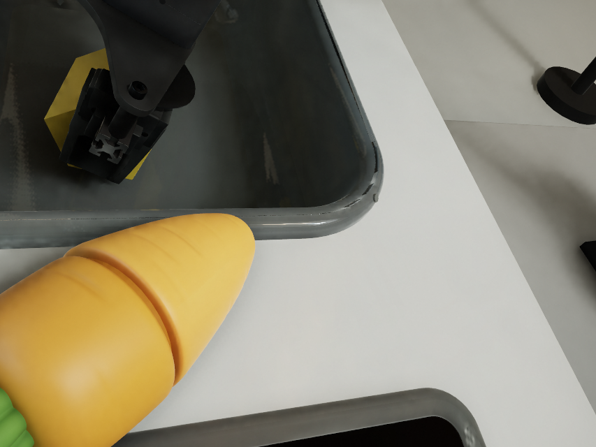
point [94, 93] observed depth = 16.5 cm
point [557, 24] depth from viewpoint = 60.4 cm
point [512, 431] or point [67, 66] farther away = Point [67, 66]
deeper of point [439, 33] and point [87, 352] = Point [439, 33]
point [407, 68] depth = 23.9 cm
